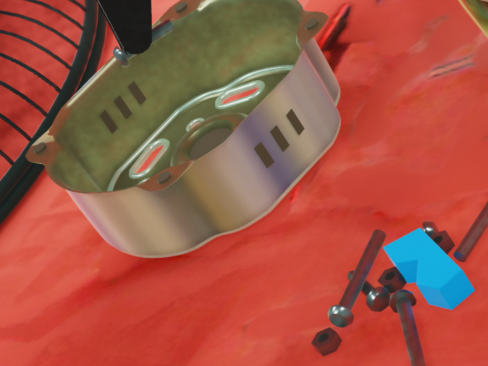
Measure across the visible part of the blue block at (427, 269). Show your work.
Real span ≈ 1.0 cm
Edge pixels: (415, 282), (445, 252)
Span in the image = √((445 - 415)² + (282 - 252)²) = 42 px
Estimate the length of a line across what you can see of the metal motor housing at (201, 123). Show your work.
Real span ≈ 8.3 cm
Edge pixels: (94, 227), (319, 11)
Span in the image = √((319 - 94)² + (227 - 11)²) = 312 px
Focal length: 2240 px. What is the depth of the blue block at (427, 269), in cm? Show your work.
Depth = focal length · real span / span in the image = 2240 · 1.0 / 42 = 53.3 cm
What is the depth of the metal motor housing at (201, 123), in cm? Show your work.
Depth = focal length · real span / span in the image = 2240 · 8.3 / 312 = 59.6 cm
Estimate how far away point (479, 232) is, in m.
0.53
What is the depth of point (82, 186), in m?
0.62
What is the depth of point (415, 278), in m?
0.53
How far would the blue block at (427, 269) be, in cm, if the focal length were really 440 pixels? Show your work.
Depth = focal length · real span / span in the image = 440 · 1.0 / 42 = 10.5 cm
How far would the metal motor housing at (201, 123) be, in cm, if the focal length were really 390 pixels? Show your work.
Depth = focal length · real span / span in the image = 390 · 8.3 / 312 = 10.4 cm
